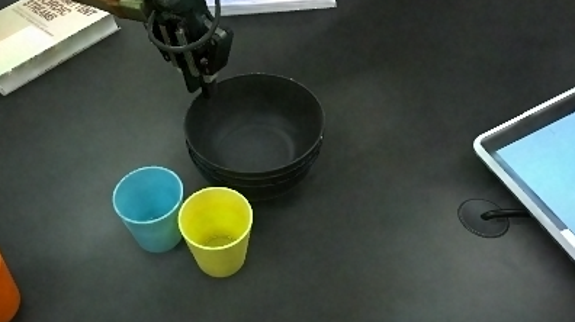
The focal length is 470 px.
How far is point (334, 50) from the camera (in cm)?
79.9
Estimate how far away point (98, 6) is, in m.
0.471
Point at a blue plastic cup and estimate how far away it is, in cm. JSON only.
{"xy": [153, 213], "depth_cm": 58.5}
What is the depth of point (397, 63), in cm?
76.3
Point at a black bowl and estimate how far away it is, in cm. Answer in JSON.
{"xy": [267, 129], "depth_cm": 63.9}
